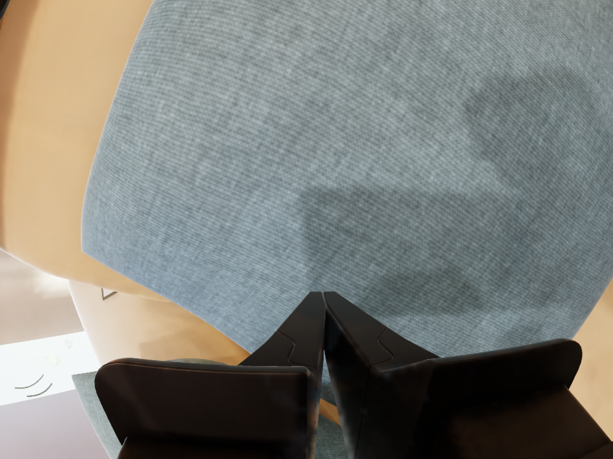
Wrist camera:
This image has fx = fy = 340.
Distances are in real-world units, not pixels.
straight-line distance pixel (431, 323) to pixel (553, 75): 0.14 m.
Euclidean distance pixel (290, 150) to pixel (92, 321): 0.53 m.
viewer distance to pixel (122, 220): 0.18 m.
